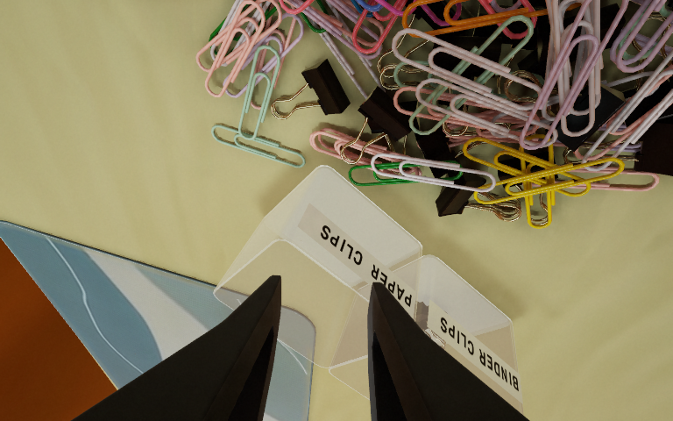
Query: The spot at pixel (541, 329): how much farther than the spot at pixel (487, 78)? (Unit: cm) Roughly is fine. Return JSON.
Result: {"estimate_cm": 10}
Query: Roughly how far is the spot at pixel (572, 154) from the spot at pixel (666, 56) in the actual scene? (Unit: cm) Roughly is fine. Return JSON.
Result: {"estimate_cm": 4}
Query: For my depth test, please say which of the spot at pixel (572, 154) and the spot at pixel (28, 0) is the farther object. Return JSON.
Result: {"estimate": "spot at pixel (28, 0)"}
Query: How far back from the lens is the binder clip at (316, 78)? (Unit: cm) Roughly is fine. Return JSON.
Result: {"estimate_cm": 15}
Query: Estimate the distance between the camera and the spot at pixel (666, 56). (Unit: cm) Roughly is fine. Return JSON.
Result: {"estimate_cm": 11}
